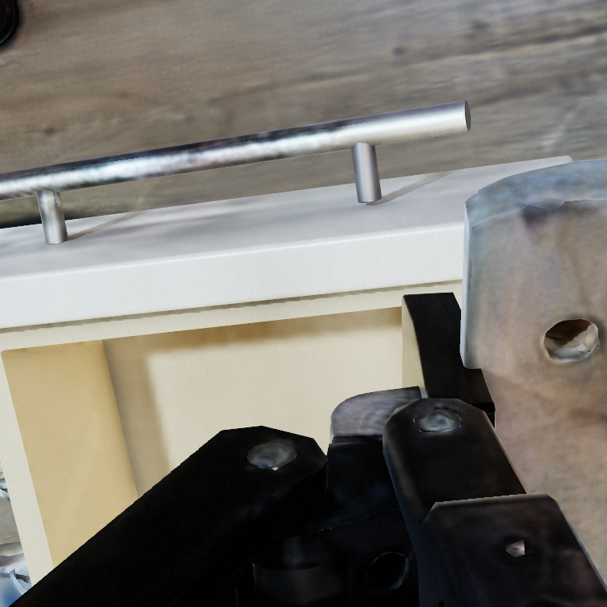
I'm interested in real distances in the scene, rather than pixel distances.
Input: How distant is point <429, 54> from point <497, 300>? Reply in plain English.
Output: Looks like 41.2 in.
Input: Find the depth of point <399, 334>. Reply in plain English.
Output: Close to 17.9 in.
Input: Point <601, 166> is how far from the camera? Reply in plain English.
Output: The depth is 5.1 in.
Input: Tell me the distance between point <601, 166> and point <375, 604>. Reply in plain English.
Output: I'd say 2.1 in.
Input: In terms of distance from the camera, by what margin does point <429, 54> exceed point <497, 300>? Reply in plain English.
Output: It's 39.9 in deeper.
Input: How far off is point <407, 164> from point <399, 334>? Reply in plain English.
Output: Roughly 29.4 in.
Input: I want to know how far point <375, 604> is from the camera. Reply in plain English.
Output: Maybe 4.9 in.
